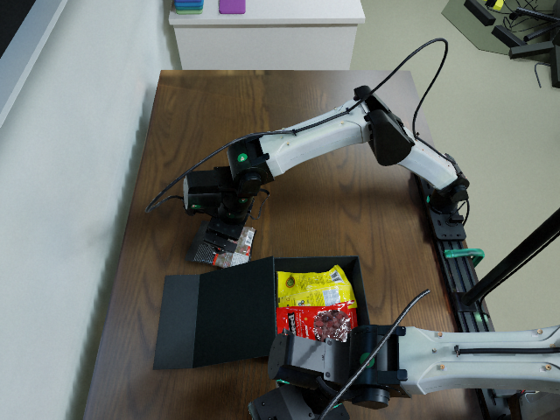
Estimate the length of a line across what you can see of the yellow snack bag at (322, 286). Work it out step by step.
Real size: about 16.0 cm
Edges: (276, 288), (351, 286)
Apparent size = sqrt((351 - 276)^2 + (288 - 286)^2) = 75 px
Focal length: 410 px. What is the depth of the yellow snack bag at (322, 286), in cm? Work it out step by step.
Depth = focal length * real size / apparent size = 410 * 16.0 / 75 = 87.5 cm
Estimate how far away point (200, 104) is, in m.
1.235
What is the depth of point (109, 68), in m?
1.060
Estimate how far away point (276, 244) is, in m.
0.960
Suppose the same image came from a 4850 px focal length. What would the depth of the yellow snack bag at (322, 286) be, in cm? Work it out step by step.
Depth = focal length * real size / apparent size = 4850 * 16.0 / 75 = 1034.7 cm
